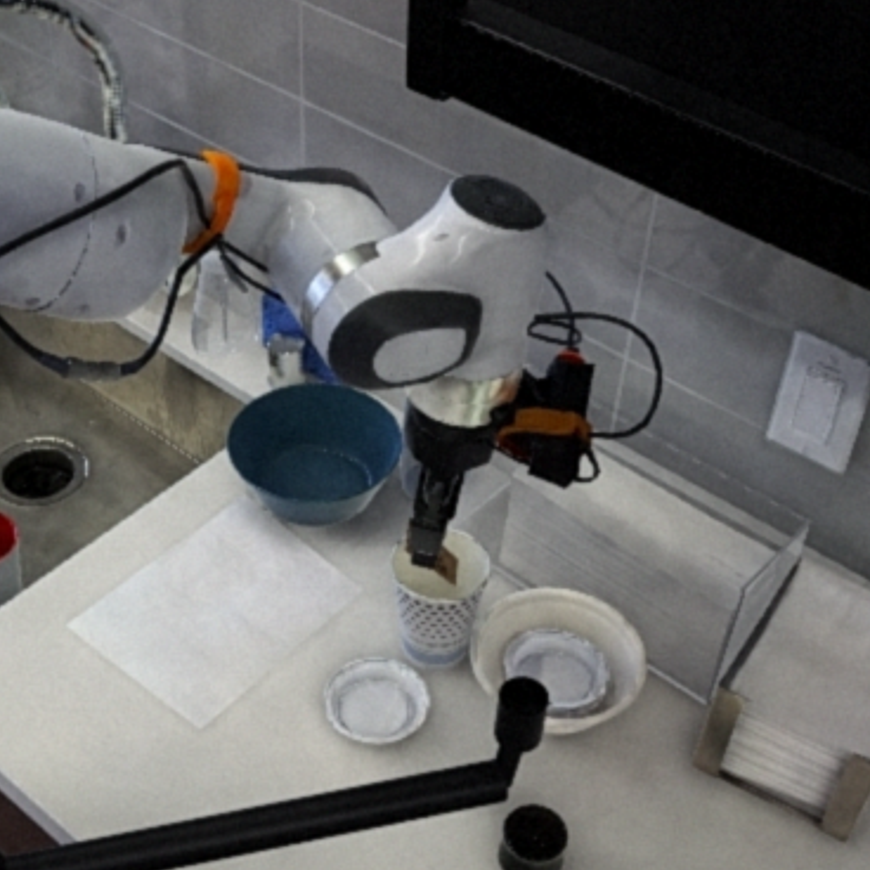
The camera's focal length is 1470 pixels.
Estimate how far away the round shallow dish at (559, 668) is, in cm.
137.9
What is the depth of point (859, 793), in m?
1.169
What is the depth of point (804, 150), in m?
0.738
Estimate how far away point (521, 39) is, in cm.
81.2
